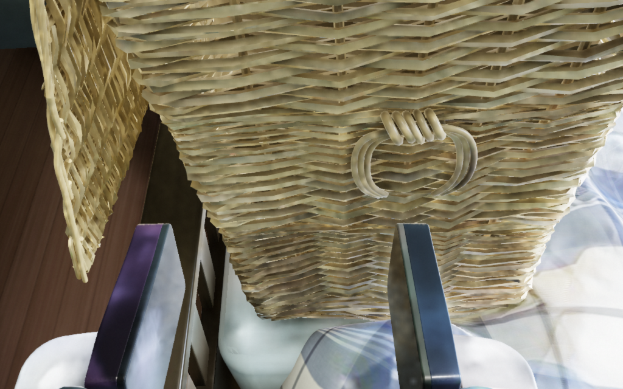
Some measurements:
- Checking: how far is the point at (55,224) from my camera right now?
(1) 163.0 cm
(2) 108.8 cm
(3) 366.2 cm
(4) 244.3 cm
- (1)
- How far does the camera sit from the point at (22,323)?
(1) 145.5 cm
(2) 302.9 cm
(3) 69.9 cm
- (1)
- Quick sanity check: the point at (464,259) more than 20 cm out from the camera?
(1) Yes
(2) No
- (1)
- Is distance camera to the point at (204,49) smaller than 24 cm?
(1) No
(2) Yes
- (1)
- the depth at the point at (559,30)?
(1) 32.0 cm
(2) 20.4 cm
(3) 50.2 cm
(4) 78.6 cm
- (1)
